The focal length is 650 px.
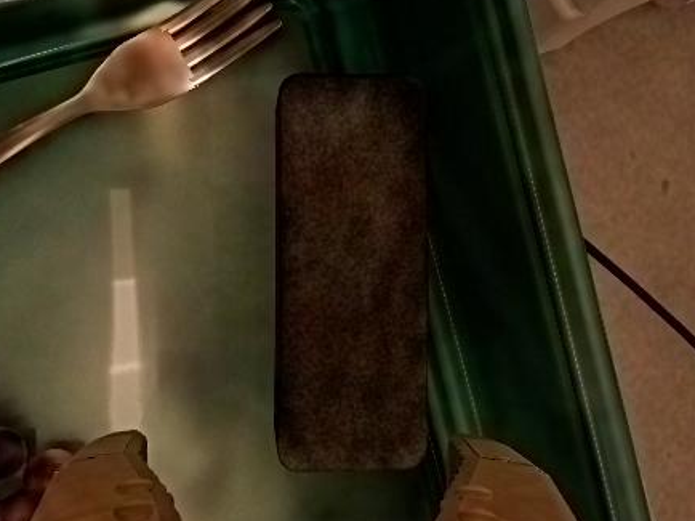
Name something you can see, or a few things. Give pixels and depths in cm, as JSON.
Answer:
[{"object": "dark eraser", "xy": [322, 189], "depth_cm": 20.3}, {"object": "fork", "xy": [154, 58], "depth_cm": 22.1}]

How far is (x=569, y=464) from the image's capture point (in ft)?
0.633

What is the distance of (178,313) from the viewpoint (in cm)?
23.0

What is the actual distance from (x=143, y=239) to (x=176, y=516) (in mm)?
136

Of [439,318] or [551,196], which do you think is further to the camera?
[439,318]

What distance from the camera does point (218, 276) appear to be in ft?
0.760

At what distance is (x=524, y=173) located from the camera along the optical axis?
0.571ft

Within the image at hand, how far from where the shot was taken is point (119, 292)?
0.226 metres

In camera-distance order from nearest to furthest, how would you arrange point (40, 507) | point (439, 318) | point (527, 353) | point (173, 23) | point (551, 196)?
1. point (40, 507)
2. point (551, 196)
3. point (527, 353)
4. point (173, 23)
5. point (439, 318)

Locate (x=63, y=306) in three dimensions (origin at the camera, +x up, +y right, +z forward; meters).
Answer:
(-0.016, -0.101, 0.223)

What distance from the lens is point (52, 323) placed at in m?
0.223

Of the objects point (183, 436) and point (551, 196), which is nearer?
point (551, 196)

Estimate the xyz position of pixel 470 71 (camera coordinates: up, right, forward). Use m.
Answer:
(0.052, 0.033, 0.183)

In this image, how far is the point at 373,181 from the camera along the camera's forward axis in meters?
0.205

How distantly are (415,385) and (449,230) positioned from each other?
5.8 cm

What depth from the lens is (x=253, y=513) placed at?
23.8 cm

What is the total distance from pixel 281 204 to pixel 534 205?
75mm

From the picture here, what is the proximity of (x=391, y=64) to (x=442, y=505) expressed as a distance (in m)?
0.164
